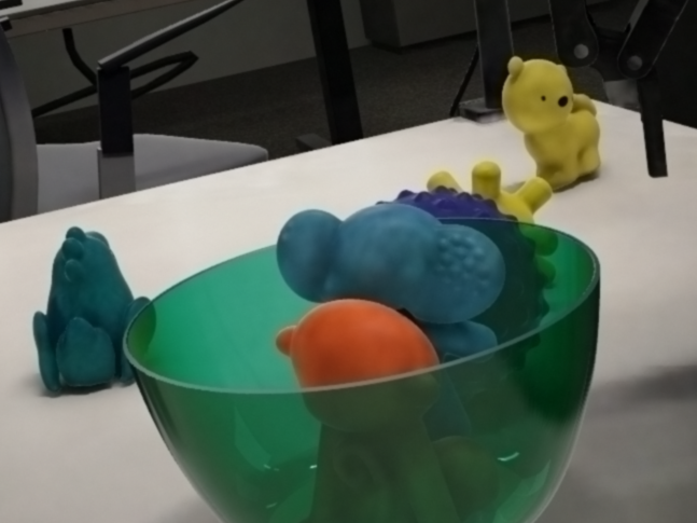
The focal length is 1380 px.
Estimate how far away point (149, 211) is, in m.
0.953
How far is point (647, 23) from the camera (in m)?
0.478
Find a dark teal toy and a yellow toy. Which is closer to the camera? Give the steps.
Dark teal toy: at (79, 340), depth: about 62.8 cm
Yellow toy: at (531, 95), depth: about 79.3 cm
Depths: 62.8 < 79.3
Closer: dark teal toy
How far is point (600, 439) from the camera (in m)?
0.494
